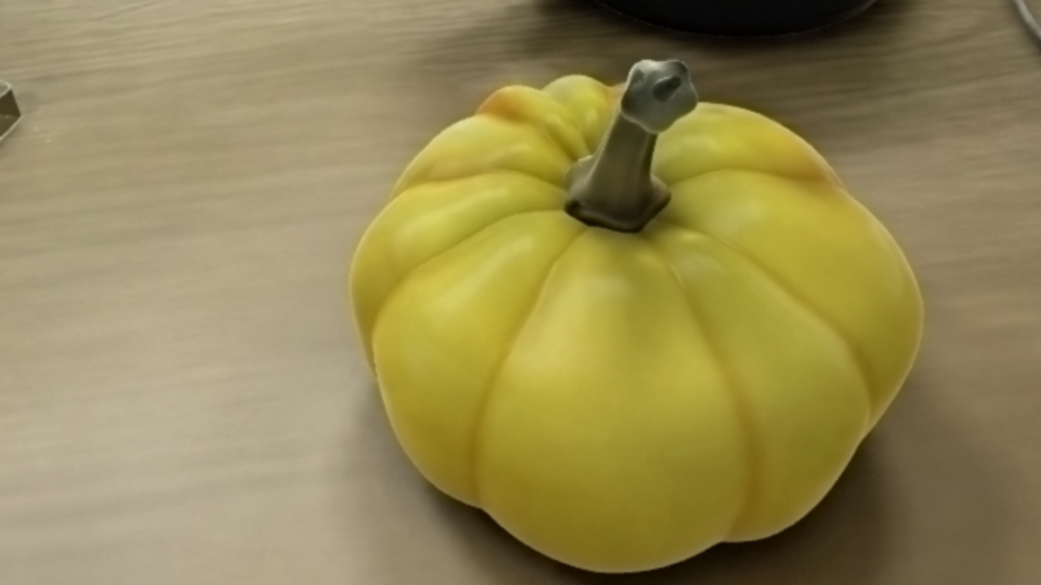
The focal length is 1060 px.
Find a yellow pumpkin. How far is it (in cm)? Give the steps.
Location: (592, 258)
Edge pixels: (402, 174), (850, 460)
Span in pixels = sqrt((850 - 402)^2 + (460 - 174)^2) = 532 px
True span ≈ 11.6 cm
Distance from the camera = focal length * true span / span in pixels = 1060 * 11.6 / 532 = 23.1 cm
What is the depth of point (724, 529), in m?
0.222
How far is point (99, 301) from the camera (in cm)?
31.7
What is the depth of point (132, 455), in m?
0.276
